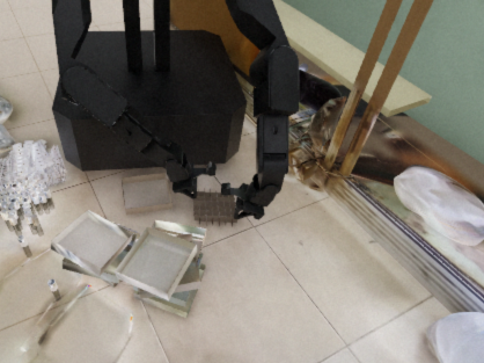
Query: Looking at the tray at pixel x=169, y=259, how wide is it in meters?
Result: 0.148m
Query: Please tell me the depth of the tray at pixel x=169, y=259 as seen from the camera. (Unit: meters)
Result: 0.899m
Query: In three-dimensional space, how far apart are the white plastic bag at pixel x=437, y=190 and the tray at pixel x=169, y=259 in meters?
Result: 0.762m
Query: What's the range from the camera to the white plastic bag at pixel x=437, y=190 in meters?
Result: 1.019m
